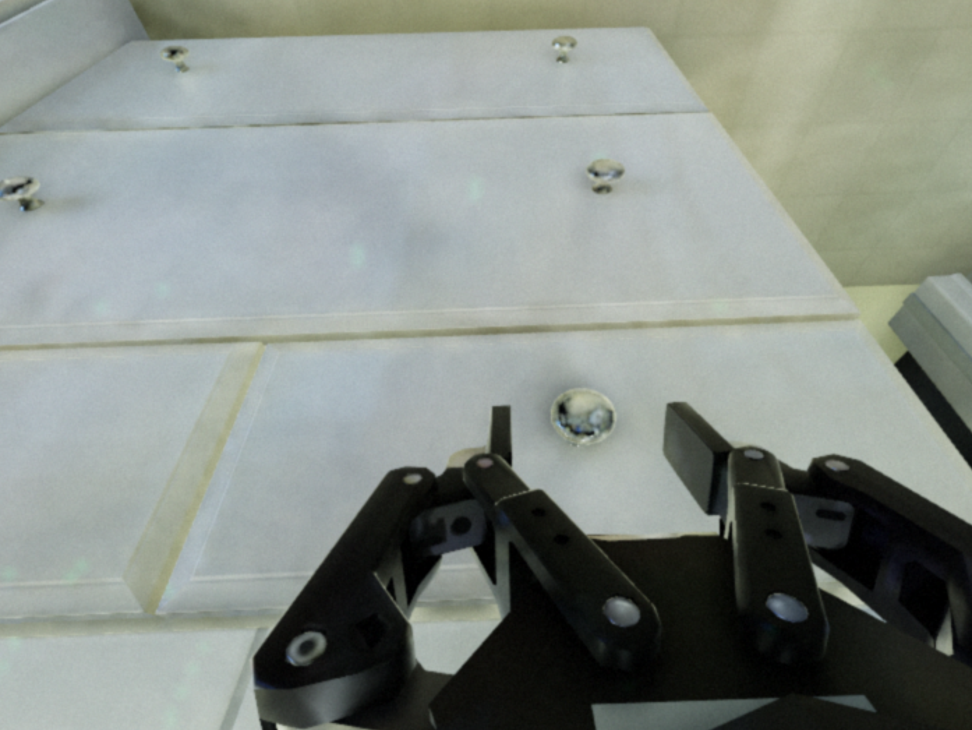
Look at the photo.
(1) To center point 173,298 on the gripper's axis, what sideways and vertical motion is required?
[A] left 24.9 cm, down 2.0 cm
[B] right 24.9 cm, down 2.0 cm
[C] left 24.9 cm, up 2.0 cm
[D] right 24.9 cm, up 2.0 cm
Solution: C
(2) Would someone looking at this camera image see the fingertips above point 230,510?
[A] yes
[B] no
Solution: A
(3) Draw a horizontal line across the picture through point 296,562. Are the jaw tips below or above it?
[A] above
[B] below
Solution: A
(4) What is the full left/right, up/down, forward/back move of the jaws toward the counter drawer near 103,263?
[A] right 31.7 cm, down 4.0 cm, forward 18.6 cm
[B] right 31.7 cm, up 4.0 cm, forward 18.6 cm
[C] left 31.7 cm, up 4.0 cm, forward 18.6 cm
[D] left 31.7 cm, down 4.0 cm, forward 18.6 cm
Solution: C
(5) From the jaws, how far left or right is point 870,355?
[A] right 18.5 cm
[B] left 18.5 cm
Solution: A
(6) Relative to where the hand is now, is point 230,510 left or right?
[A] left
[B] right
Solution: A
